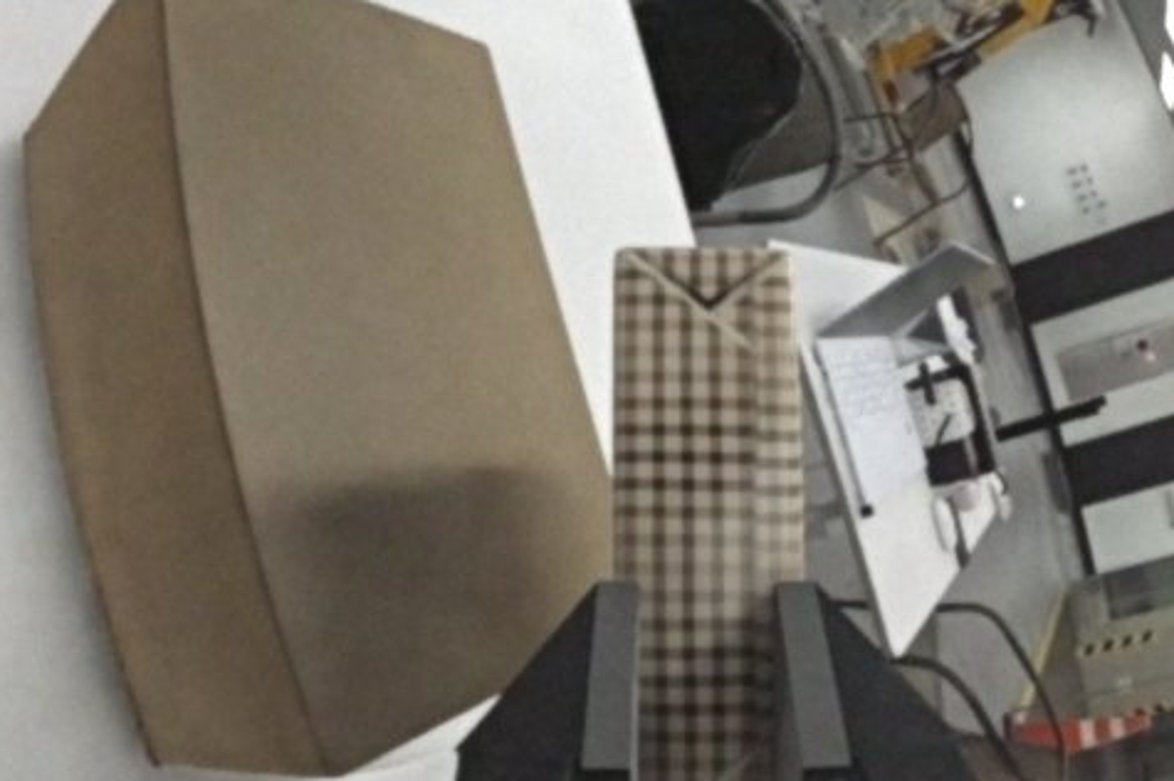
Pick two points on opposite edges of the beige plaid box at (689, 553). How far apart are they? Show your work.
Physical size: about 3.0 cm
Edge pixels: (610, 553), (802, 553)
Size in pixels = 802 - 610 = 192 px
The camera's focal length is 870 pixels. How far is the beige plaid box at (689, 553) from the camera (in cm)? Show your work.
Depth = focal length * physical size / size in pixels = 870 * 3.0 / 192 = 13.6 cm
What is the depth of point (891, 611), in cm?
114.3
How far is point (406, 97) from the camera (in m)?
0.257
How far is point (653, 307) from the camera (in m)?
0.142
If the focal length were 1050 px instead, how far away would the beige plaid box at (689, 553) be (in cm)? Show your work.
Depth = focal length * physical size / size in pixels = 1050 * 3.0 / 192 = 16.4 cm
